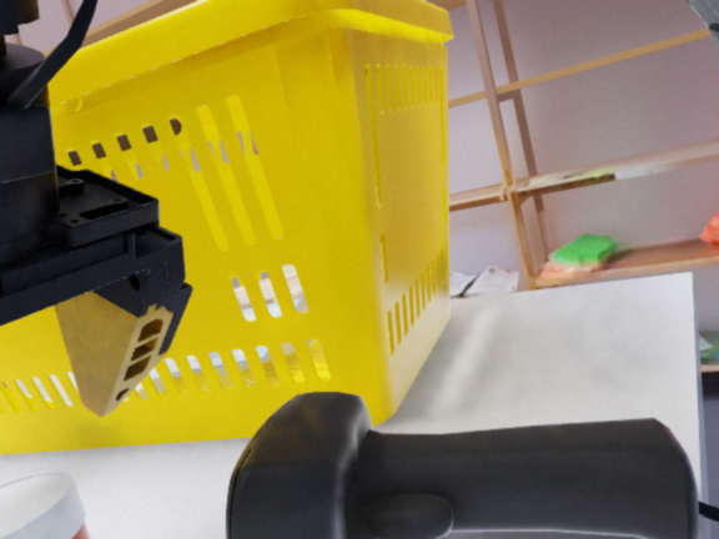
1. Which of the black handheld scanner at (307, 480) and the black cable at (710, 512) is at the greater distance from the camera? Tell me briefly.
The black cable is further.
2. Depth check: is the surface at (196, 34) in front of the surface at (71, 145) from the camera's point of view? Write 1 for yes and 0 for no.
1
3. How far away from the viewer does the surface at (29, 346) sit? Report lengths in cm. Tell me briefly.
Close to 41 cm.
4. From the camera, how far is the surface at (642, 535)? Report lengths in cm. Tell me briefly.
The surface at (642, 535) sits about 21 cm away.
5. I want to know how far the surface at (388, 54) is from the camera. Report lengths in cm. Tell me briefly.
Maybe 35 cm.
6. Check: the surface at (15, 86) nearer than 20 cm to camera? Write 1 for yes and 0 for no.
1
